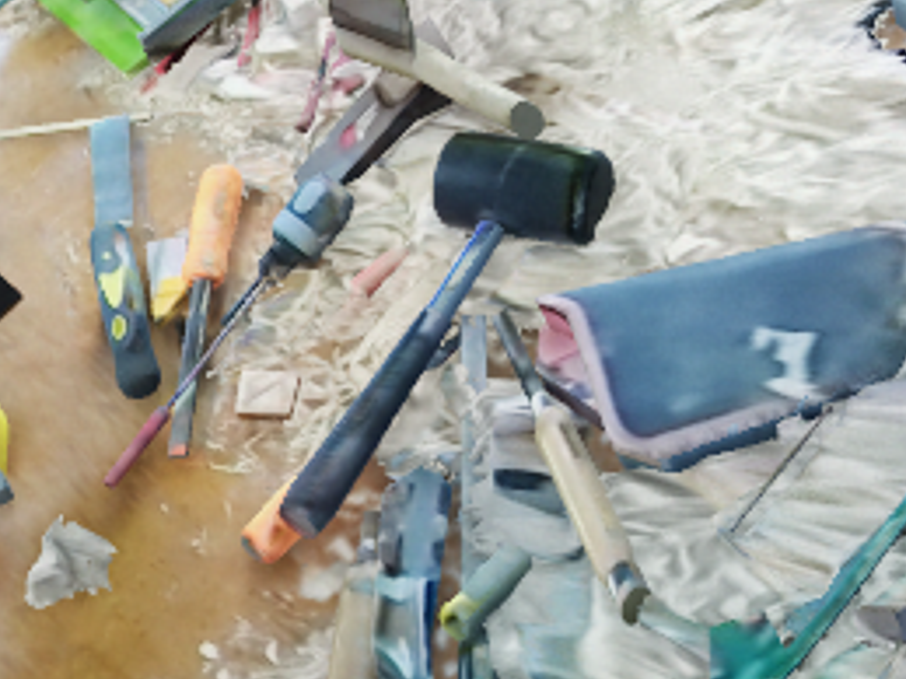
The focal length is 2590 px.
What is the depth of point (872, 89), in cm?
153.8
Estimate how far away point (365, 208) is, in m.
1.543
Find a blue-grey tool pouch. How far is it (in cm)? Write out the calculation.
Pixel: (683, 344)
Endpoints: (733, 256), (773, 440)
Size in the image = √((773 - 733)² + (440 - 256)²) = 188 px
Real size ≈ 10.8 cm
Distance from the camera = focal length × real size / size in the image = 2590 × 10.8 / 188 = 148.8 cm
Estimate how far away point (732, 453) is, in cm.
138.4
